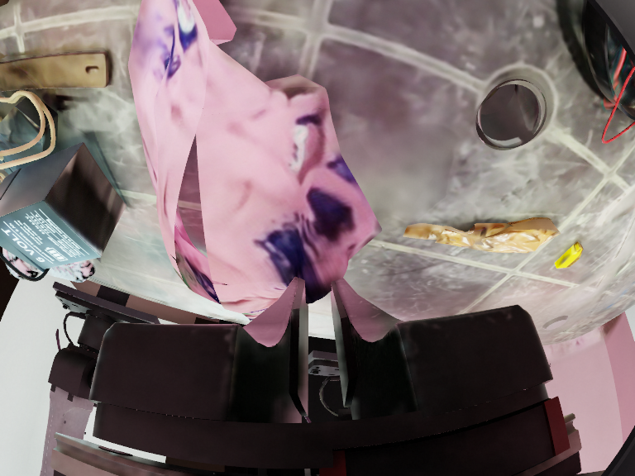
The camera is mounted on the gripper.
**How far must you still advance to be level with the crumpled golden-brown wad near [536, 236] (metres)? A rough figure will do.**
0.03m forward.

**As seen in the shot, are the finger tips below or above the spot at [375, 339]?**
Above.

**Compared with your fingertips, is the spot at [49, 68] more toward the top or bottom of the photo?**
Top.

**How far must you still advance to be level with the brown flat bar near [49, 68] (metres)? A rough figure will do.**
0.08m forward.

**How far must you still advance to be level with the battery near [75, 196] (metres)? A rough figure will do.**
0.05m forward.

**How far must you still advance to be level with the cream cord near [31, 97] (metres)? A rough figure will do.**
0.08m forward.

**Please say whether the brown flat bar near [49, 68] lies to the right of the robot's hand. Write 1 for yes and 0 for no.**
0

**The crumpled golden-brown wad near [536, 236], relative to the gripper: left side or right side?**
right

